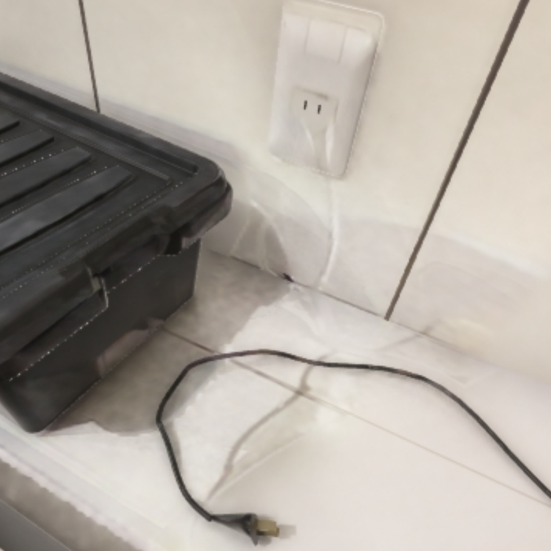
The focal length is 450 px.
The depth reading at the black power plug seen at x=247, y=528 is 11.5 inches.
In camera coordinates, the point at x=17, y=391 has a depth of 12.1 inches.
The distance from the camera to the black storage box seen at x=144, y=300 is 15.9 inches.
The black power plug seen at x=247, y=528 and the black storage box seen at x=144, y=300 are 8.3 inches apart.
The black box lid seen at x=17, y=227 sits 12.9 inches from the camera.
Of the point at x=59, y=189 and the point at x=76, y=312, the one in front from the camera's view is the point at x=76, y=312.
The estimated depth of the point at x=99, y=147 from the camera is 17.0 inches.
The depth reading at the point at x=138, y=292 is 15.2 inches.
